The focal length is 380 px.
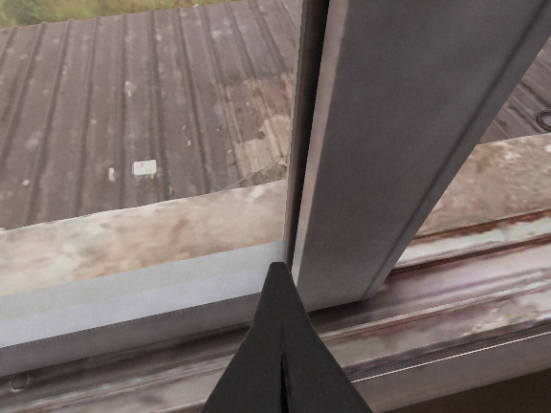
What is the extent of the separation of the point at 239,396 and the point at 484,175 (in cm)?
28.2

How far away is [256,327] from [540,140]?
32.9 cm

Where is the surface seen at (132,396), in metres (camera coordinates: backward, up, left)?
(-0.196, -0.099, 0.075)

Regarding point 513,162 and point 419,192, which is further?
point 513,162

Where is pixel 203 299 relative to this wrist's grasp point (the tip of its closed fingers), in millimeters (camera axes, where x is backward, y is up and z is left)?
(-51, -21, 35)

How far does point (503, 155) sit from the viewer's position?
0.306m

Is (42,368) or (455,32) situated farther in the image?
(42,368)

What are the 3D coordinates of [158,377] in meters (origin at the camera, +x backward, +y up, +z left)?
(-0.194, -0.088, 0.060)

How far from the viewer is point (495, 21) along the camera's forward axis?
7.8 cm

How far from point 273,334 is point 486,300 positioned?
18.3 centimetres

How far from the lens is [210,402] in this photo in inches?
2.77

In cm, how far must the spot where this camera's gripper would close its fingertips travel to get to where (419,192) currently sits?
5.6

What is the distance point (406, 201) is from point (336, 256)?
0.133 ft

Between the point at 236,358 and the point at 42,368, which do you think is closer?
the point at 236,358

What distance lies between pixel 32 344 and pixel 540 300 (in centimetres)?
27.6

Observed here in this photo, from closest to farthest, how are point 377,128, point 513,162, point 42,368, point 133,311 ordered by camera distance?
point 377,128 → point 133,311 → point 42,368 → point 513,162

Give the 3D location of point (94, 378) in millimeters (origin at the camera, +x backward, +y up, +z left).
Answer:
(-201, -92, 98)

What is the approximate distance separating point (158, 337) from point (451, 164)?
16.6cm

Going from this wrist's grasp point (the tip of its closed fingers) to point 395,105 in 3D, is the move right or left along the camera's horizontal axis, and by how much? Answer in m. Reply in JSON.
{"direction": "right", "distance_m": 0.028}

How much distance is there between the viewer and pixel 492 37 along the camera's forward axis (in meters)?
0.081

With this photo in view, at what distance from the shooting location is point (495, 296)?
22.1cm

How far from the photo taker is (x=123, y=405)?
0.193 metres

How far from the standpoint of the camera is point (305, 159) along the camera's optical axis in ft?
0.381

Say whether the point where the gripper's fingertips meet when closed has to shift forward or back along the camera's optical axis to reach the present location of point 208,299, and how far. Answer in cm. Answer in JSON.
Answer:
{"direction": "forward", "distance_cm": 5.1}

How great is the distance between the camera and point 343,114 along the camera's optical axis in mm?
90

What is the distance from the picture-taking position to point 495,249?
247 millimetres

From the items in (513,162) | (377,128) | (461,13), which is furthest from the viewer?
(513,162)
